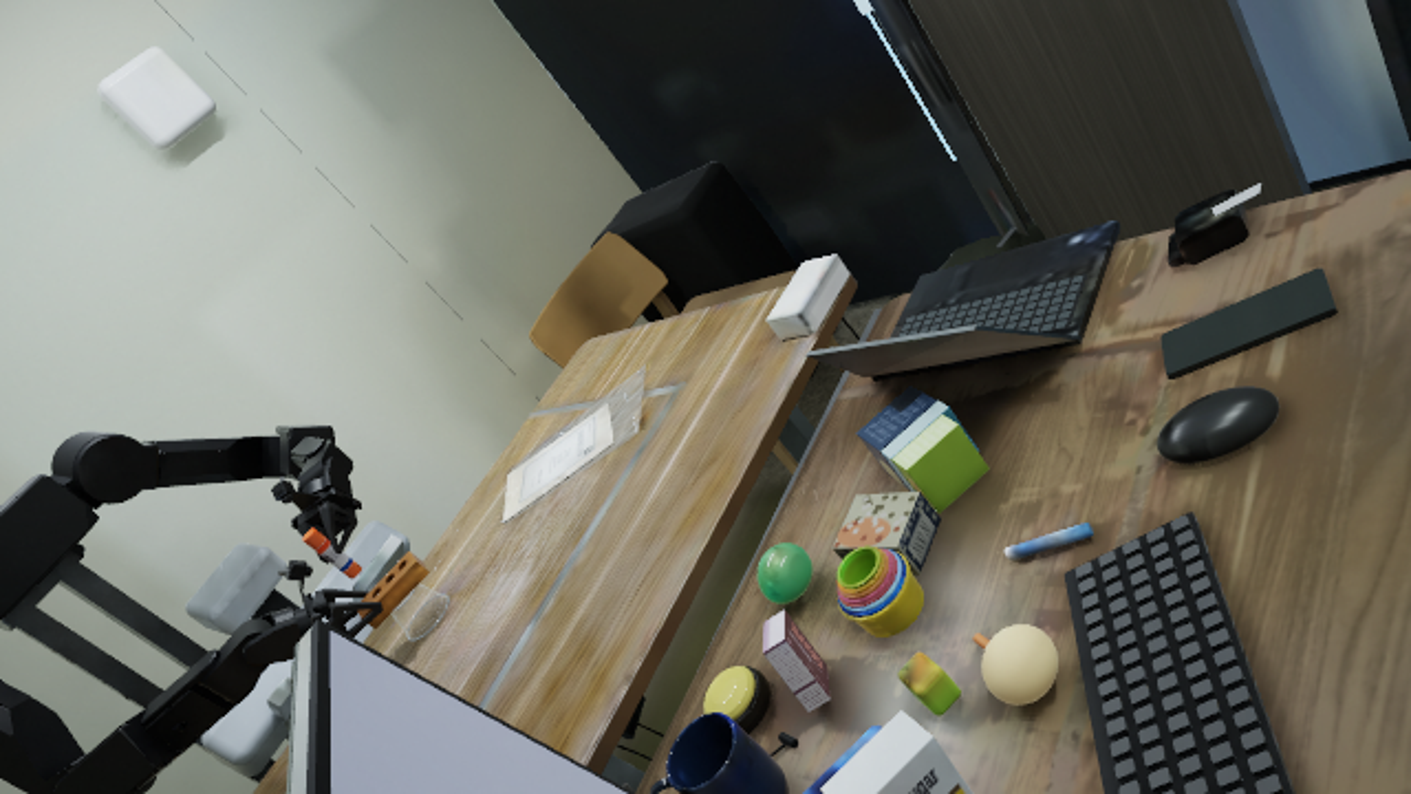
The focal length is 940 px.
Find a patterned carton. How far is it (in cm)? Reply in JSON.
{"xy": [887, 530], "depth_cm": 102.6}
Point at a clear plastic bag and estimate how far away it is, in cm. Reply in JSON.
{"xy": [525, 484], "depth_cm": 165.0}
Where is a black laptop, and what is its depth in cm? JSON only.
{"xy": [975, 329], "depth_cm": 99.1}
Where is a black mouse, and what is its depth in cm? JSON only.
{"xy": [1244, 422], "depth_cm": 87.4}
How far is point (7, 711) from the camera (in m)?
1.39
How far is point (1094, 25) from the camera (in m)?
1.87
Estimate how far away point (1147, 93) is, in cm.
189.6
